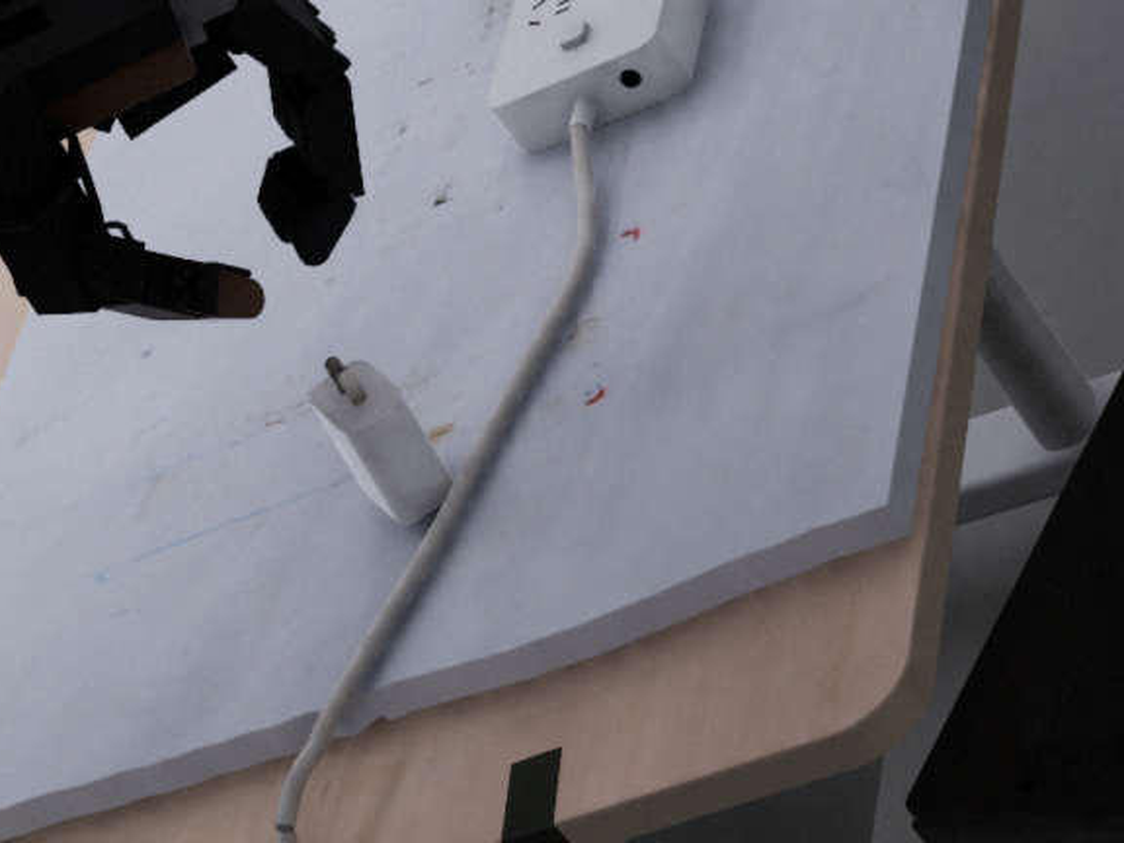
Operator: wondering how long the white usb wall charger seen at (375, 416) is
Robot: roughly 0.07 metres
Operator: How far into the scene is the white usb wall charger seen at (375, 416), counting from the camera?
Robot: roughly 1.60 metres
